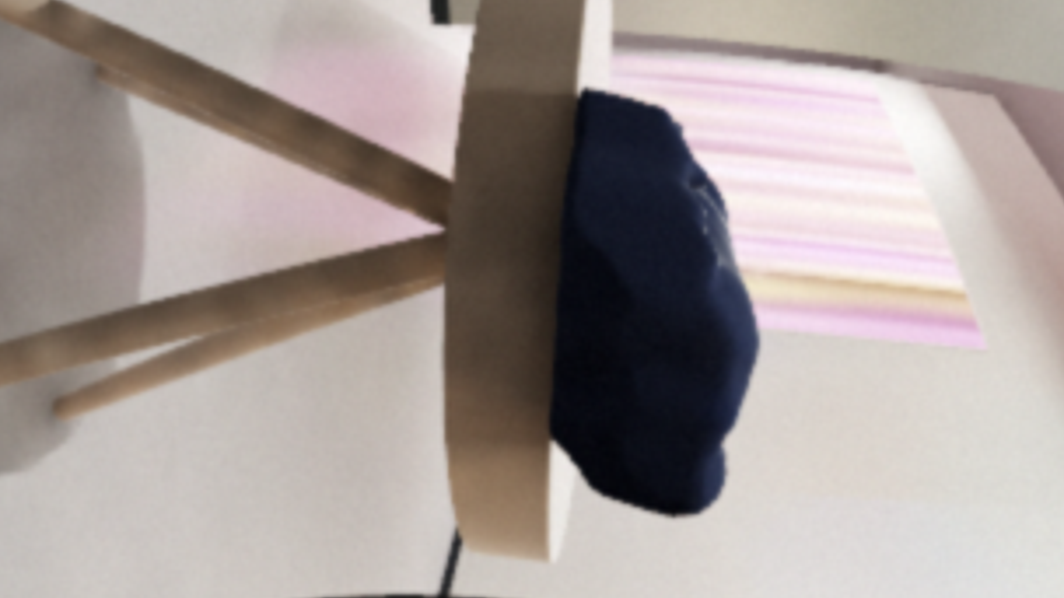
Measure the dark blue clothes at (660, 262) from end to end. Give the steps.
Actual size ≈ 12.5 cm
Endpoints: (646, 510), (669, 115)
Size in pixels = √((669 − 646)² + (510 − 115)²) = 396 px
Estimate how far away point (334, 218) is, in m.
1.310
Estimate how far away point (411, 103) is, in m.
1.682
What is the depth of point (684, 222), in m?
0.228
